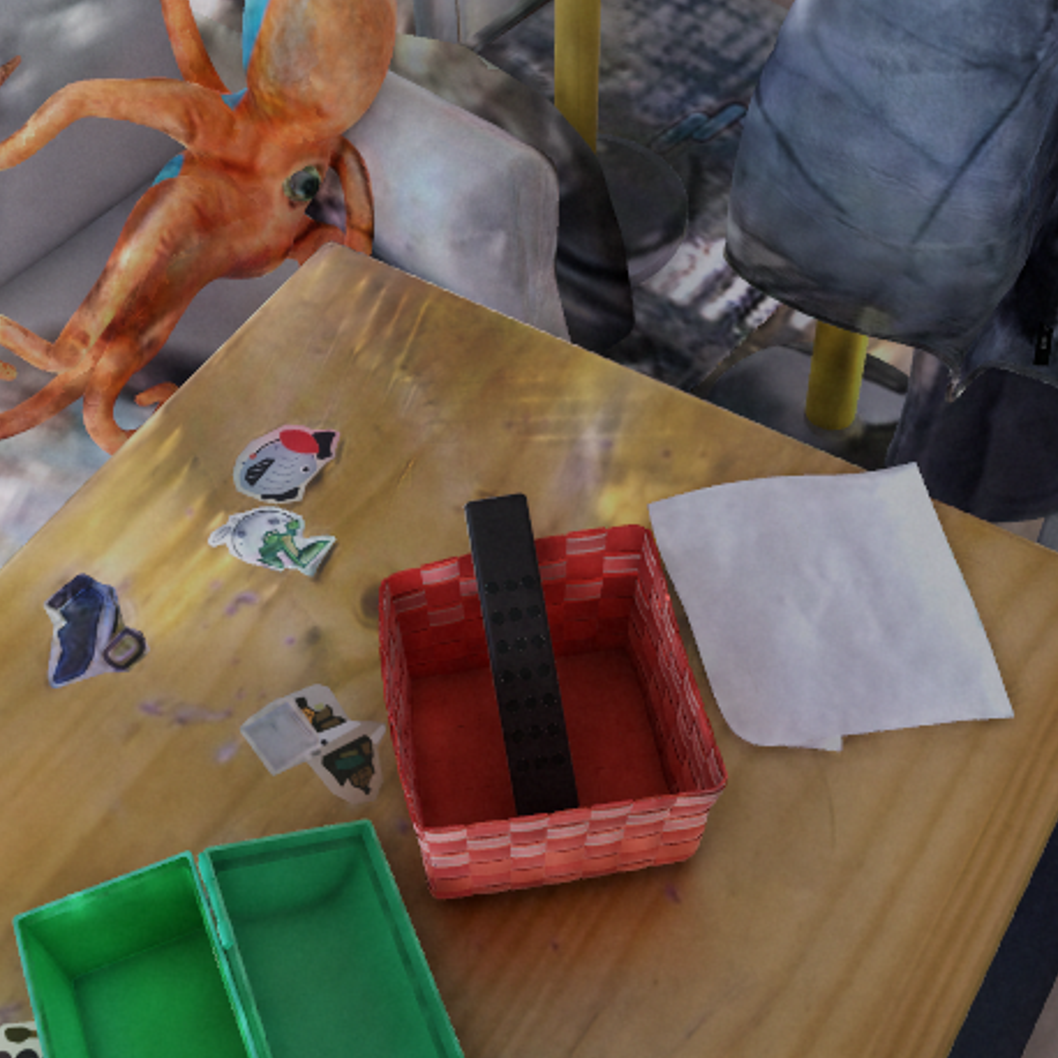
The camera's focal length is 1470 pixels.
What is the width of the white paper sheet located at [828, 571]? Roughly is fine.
Maybe 5 inches.
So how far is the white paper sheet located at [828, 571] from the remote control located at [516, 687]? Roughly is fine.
It comes to 7 inches.
